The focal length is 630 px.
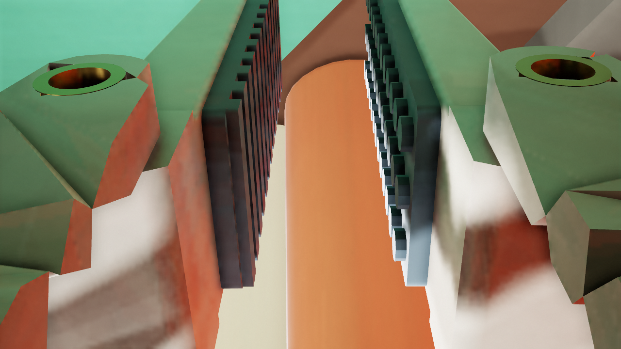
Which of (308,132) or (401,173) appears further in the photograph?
(308,132)

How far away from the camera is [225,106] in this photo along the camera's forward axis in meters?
0.053

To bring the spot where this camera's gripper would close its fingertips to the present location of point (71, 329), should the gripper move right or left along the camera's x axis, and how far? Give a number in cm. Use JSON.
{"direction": "left", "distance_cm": 2.0}

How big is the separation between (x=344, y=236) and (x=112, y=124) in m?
0.116

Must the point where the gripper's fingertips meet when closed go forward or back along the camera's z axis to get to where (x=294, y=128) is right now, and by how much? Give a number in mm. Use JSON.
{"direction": "forward", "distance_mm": 74}

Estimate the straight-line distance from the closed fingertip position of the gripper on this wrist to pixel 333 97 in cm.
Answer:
6.9

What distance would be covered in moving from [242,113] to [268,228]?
4.93 inches

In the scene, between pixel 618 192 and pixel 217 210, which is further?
pixel 217 210

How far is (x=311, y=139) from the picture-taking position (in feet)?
0.549

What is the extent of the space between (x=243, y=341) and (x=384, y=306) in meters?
0.044

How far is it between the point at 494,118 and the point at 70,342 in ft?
0.114

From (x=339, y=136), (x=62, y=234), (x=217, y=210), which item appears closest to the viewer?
(x=62, y=234)

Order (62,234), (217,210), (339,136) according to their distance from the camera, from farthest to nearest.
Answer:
(339,136)
(217,210)
(62,234)

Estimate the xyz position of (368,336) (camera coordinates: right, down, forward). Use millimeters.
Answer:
(12, 35, 135)

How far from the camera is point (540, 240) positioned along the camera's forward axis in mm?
42

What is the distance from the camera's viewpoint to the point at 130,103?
38mm

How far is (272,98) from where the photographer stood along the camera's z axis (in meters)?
0.088

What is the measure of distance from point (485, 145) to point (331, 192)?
11.4 centimetres

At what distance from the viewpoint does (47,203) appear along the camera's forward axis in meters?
0.029

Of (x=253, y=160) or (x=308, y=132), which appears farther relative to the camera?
(x=308, y=132)

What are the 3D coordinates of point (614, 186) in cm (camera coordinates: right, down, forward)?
(1.4, 0.1, 2.9)

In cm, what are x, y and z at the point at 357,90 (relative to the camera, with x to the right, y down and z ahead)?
(1.3, -2.3, 17.0)

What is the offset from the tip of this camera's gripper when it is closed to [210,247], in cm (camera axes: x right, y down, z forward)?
(-1.1, 2.9, -4.6)

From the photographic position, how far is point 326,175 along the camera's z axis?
15.9 cm

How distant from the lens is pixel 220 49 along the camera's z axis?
2.51 inches

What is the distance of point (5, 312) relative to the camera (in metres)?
0.022
